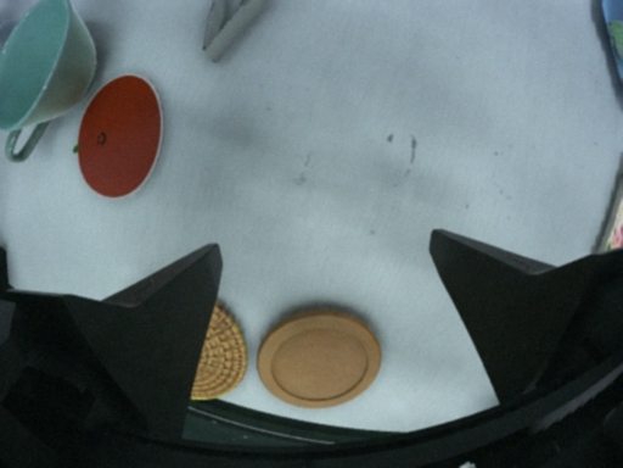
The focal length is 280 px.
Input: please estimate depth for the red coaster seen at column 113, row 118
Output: 14.5 cm.
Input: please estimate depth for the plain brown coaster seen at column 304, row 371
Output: 18.4 cm.
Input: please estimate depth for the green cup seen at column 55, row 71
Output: 8.5 cm.
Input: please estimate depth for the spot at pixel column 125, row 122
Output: 14.7 cm.
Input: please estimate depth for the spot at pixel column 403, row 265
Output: 17.9 cm.
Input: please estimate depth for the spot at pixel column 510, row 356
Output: 6.2 cm.
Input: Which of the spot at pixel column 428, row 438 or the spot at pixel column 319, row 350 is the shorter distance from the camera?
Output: The spot at pixel column 428, row 438.
